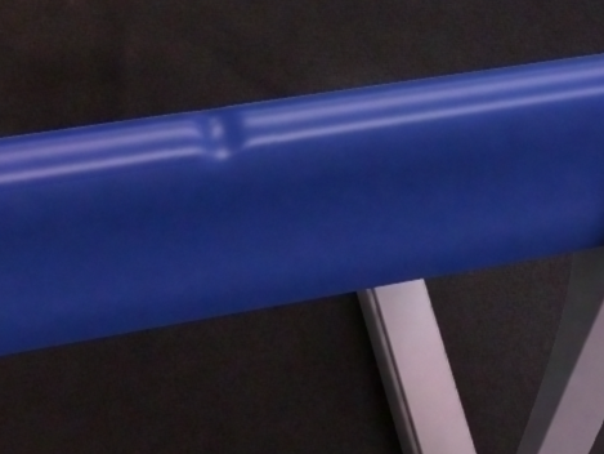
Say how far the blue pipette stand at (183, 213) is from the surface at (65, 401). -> 25.2 cm
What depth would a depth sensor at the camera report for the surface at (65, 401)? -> 73.1 cm
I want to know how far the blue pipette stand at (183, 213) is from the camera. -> 49.6 cm
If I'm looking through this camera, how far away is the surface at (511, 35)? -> 85.6 cm
